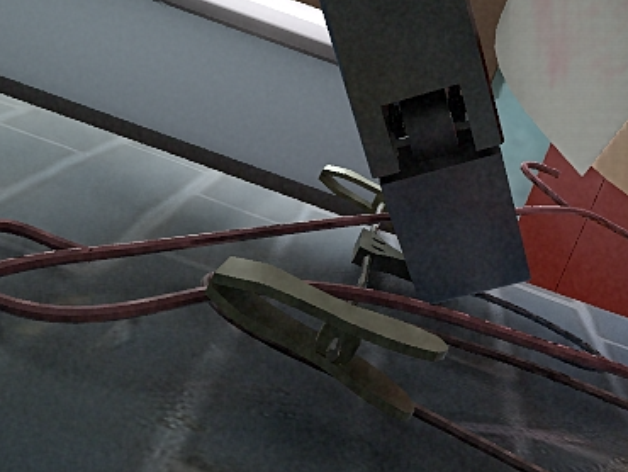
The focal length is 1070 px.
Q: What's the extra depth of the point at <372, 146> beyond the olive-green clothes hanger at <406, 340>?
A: 0.064 m.
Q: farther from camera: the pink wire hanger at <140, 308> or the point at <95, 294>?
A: The point at <95, 294>.
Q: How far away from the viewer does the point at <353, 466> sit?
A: 0.213 m.
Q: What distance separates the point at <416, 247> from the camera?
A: 0.299 m.
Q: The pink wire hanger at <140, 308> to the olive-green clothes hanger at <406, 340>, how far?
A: 0.055 m.
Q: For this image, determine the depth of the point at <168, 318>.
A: 0.255 m.
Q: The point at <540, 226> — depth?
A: 1.946 m.
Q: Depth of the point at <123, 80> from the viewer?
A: 1.926 m.
